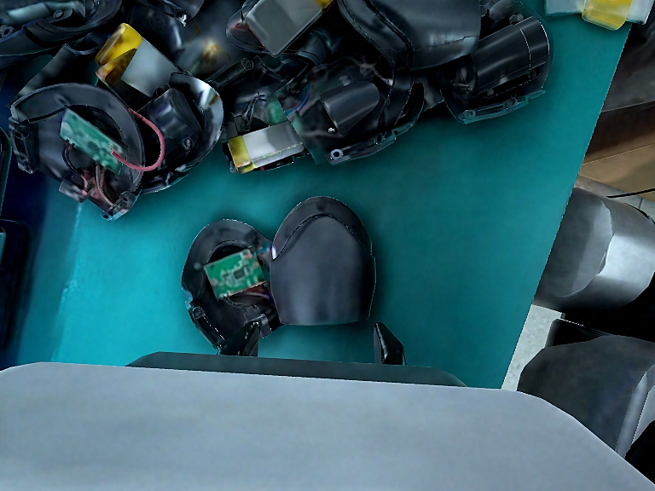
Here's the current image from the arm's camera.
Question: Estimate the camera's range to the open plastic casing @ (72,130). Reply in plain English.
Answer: The camera is separated from the open plastic casing @ (72,130) by 155 millimeters.

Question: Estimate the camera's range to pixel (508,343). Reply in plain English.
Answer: The camera is separated from pixel (508,343) by 189 millimeters.

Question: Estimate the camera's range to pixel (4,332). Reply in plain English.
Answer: The camera is separated from pixel (4,332) by 185 millimeters.

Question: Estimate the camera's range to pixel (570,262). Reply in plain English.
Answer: The camera is separated from pixel (570,262) by 244 millimeters.

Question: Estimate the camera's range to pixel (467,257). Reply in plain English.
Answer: The camera is separated from pixel (467,257) by 189 millimeters.

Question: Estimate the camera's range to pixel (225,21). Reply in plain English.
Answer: The camera is separated from pixel (225,21) by 171 millimeters.

